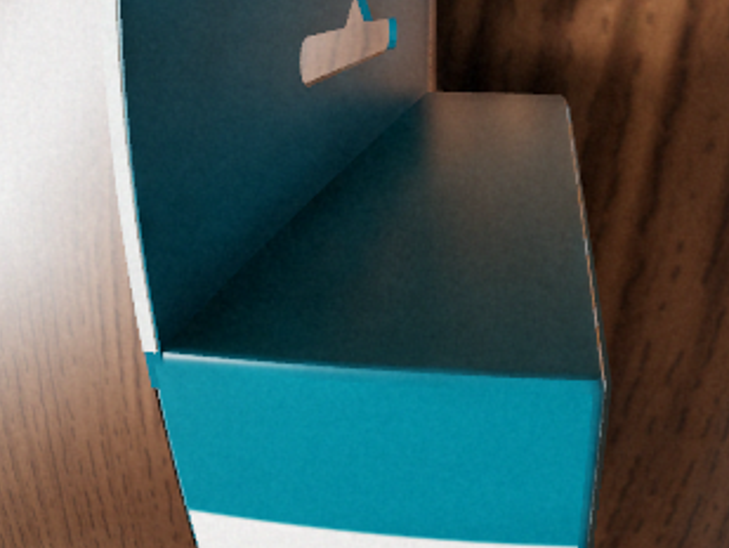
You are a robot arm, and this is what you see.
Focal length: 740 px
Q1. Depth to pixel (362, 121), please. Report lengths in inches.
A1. The depth is 2.6 in.

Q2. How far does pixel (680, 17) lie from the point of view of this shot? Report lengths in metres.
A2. Close to 0.091 m.

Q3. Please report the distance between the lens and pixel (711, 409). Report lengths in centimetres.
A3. Looks like 11.2 cm.

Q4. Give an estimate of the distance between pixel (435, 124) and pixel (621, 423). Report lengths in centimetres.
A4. Best guess: 6.7 cm.

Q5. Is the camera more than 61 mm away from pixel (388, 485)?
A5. No

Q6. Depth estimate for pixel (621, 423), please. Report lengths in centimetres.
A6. Somewhere near 11.7 cm.

